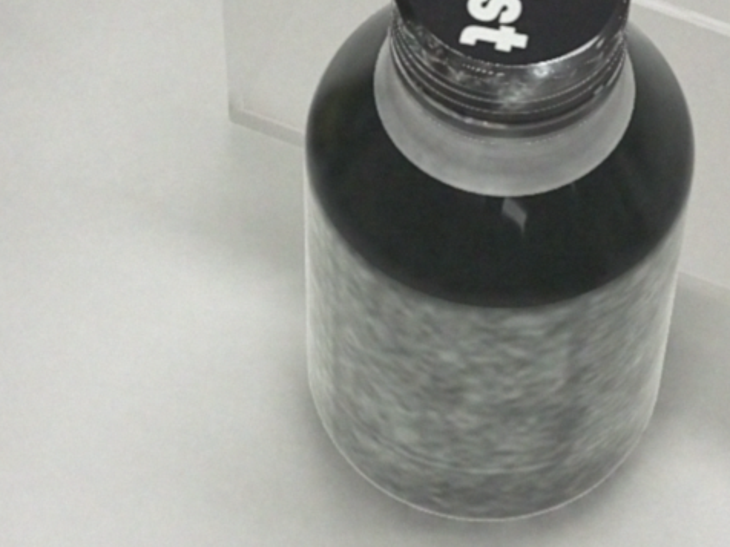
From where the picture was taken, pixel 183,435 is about 624 millimeters away.
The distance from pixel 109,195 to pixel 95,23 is 40 millimeters.
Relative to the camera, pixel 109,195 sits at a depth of 650 millimeters.
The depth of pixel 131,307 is 638 millimeters.
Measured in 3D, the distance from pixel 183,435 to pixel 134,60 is 85 millimeters.
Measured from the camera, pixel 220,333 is 635 millimeters away.
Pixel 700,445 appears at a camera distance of 624 millimeters.
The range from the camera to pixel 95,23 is 670 millimeters.
